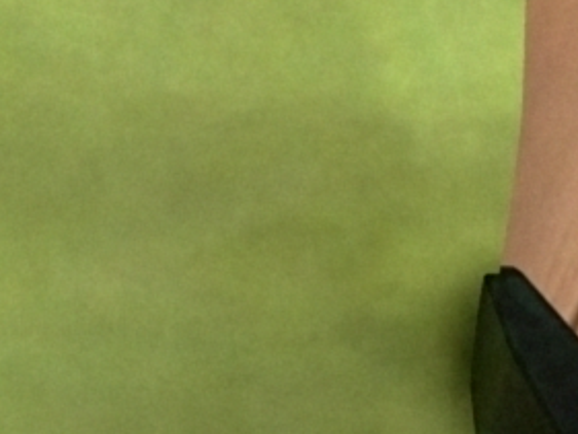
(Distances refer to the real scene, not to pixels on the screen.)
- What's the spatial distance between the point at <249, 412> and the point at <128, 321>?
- approx. 0.017 metres
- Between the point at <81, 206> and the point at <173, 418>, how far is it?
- approx. 0.027 metres
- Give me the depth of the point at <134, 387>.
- approx. 0.141 metres
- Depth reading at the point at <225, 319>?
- approx. 0.139 metres
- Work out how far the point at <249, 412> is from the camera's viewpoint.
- approx. 0.143 metres
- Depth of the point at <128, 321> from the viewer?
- approx. 0.138 metres
